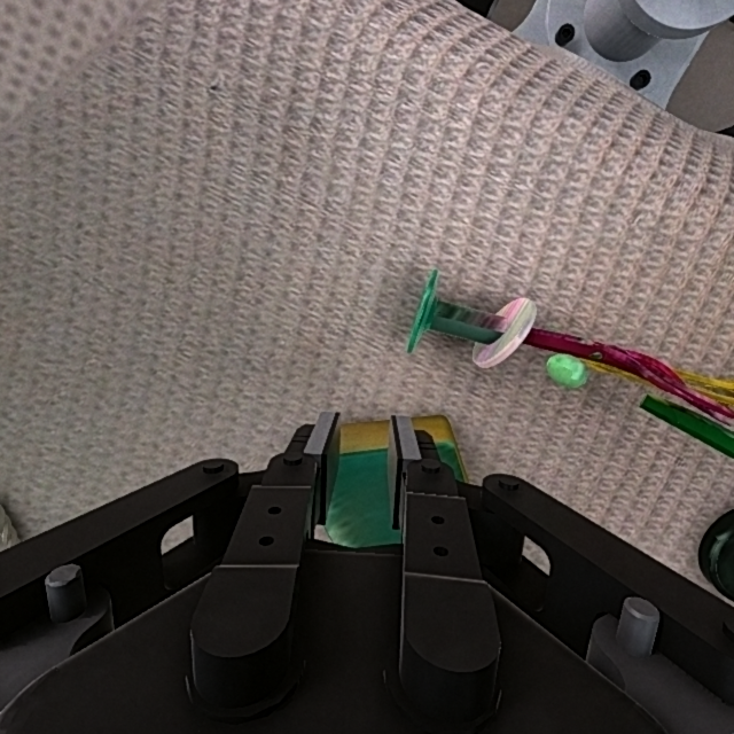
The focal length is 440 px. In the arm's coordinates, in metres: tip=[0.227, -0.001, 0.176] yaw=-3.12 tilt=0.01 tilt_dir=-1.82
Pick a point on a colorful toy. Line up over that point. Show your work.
Colorful toy: pixel (481, 325)
Where the gripper would land: (368, 385)
Offset right in the picture ≈ 0.046 m
Offset up in the picture ≈ 0.038 m
Picture right, in the arm's axes = (cos(yaw), sin(yaw)) = (cos(-3.12), sin(-3.12)) = (-1.000, -0.022)
Picture up, in the arm's axes = (-sin(yaw), cos(yaw)) = (0.022, -1.000)
Move = offset right × picture right + offset up × picture up = 0.046 × (-1.000, -0.022) + 0.038 × (0.022, -1.000) = (-0.045, -0.039) m
Goal = tip + move = (0.227, -0.001) + (-0.045, -0.039) = (0.182, -0.040) m
Length of the move = √((-0.045)² + (-0.039)²) = 0.060 m
Lined up before moving (within 0.02 m)? 0.060 ≥ 0.02, so no
